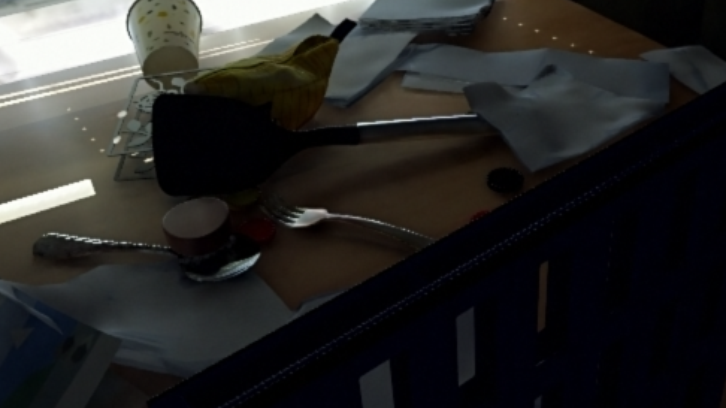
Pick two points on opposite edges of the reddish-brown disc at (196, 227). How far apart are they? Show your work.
Actual size ≈ 5.2 cm
Endpoints: (164, 236), (231, 219)
Apparent size = sqrt((231 - 164)^2 + (236 - 219)^2) = 69 px
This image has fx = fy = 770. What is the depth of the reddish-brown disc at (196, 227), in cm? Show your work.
Distance = focal length * actual size / apparent size = 770 * 5.2 / 69 = 58.0 cm
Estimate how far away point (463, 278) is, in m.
0.215
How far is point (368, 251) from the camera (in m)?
0.609
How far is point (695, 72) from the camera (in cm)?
81.0
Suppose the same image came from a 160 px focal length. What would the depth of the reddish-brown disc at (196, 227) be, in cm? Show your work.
Distance = focal length * actual size / apparent size = 160 * 5.2 / 69 = 12.1 cm
